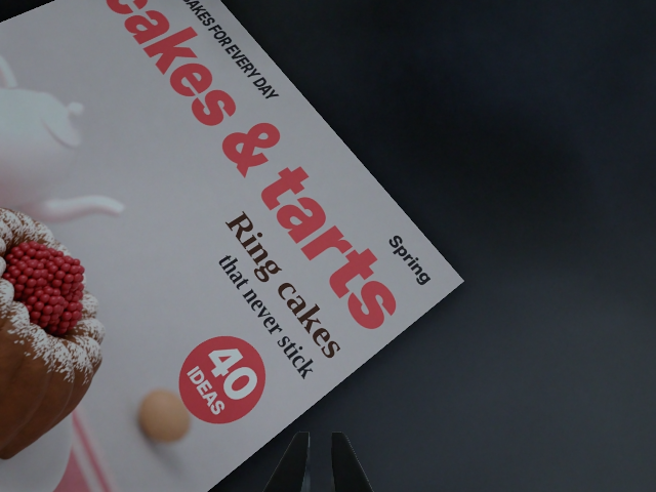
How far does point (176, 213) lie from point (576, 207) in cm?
17.6

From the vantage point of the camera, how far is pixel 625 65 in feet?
0.812

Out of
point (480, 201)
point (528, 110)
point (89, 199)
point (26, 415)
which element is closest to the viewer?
point (26, 415)

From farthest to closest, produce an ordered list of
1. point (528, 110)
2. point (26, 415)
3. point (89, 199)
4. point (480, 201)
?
point (528, 110), point (480, 201), point (89, 199), point (26, 415)

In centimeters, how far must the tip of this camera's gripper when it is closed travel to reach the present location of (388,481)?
6.2

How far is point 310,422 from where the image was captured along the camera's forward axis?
6.57 inches

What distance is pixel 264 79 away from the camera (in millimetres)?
211

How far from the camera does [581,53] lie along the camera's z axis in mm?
247

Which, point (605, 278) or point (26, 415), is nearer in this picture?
point (26, 415)

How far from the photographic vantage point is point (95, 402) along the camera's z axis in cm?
15.7

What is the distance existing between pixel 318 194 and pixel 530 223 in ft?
0.314

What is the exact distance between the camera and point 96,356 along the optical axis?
0.162 metres

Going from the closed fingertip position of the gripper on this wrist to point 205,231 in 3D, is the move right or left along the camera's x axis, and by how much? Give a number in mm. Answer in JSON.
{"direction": "left", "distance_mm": 46}

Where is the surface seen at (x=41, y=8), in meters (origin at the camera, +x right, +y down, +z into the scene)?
(-0.130, -0.108, 0.211)

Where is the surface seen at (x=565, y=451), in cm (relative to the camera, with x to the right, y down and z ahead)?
(8.9, 7.7, 17.4)

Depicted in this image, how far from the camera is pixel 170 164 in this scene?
0.626ft

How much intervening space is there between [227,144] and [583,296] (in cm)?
16.5

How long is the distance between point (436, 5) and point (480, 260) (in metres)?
0.143

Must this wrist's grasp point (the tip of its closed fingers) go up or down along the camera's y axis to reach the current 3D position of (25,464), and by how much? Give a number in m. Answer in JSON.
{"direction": "down", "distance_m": 0.019}

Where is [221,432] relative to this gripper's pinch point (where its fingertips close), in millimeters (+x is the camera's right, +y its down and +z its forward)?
(-34, 12, 42)

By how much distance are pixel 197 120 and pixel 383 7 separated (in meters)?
0.119

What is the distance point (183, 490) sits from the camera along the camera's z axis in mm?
151

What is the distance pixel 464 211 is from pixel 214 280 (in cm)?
11.1

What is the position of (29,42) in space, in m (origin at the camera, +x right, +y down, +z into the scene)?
(-0.131, -0.089, 0.204)

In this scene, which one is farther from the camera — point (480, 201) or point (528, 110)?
point (528, 110)

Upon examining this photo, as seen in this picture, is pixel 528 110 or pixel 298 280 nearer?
pixel 298 280

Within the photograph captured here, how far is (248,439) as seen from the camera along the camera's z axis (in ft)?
0.518
